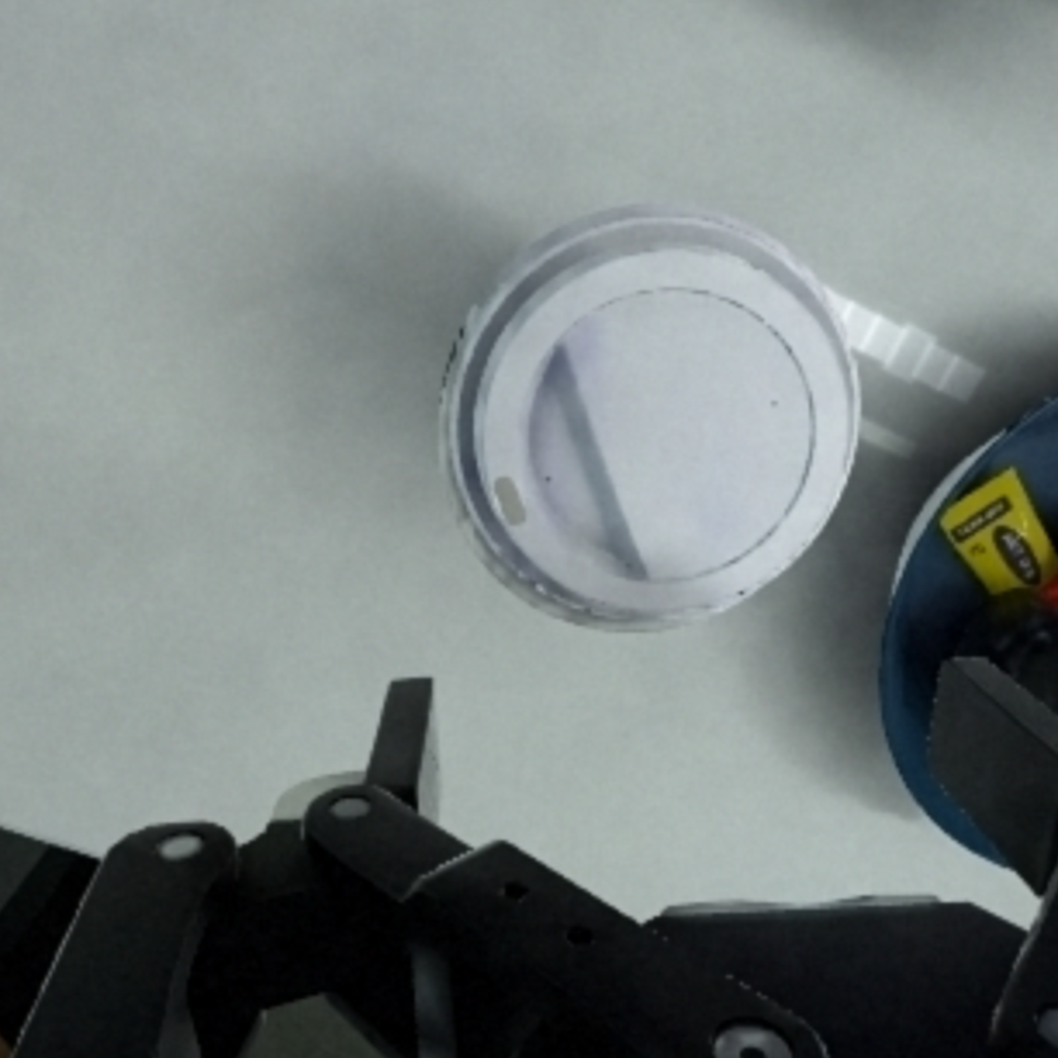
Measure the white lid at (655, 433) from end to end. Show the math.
Physical span ≈ 8.4 cm
Endpoints: (645, 204), (664, 618)
Apparent span = √((664 − 645)² + (618 − 204)²) = 414 px
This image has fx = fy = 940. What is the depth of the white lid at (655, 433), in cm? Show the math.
Distance = focal length × physical span ÷ apparent span = 940 × 8.4 ÷ 414 = 19.1 cm
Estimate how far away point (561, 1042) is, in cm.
8.1
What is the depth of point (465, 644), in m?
0.345
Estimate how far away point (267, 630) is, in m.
0.339
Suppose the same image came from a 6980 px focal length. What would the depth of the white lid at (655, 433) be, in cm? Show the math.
Distance = focal length × physical span ÷ apparent span = 6980 × 8.4 ÷ 414 = 141.6 cm
